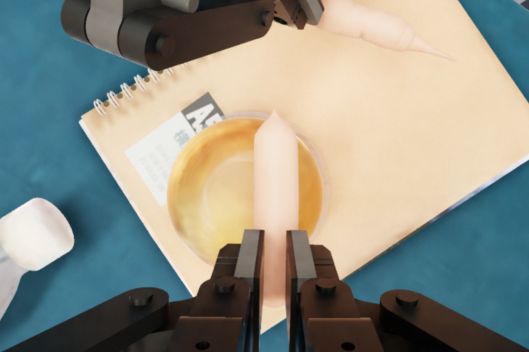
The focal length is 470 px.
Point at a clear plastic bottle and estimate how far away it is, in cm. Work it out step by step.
Pixel: (20, 232)
Opposite edges: (6, 252), (64, 216)
Span in pixels = √((64 - 6)² + (252 - 216)²) = 68 px
Real span ≈ 3.3 cm
Distance from the camera = focal length × real span / span in pixels = 470 × 3.3 / 68 = 22.8 cm
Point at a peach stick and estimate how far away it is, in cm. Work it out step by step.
Pixel: (335, 9)
Opposite edges: (376, 45), (388, 11)
Span in pixels = √((388 - 376)² + (45 - 11)²) = 36 px
Real span ≈ 1.4 cm
Distance from the camera = focal length × real span / span in pixels = 470 × 1.4 / 36 = 18.3 cm
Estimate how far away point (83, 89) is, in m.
0.26
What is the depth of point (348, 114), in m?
0.26
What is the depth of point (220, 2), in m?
0.12
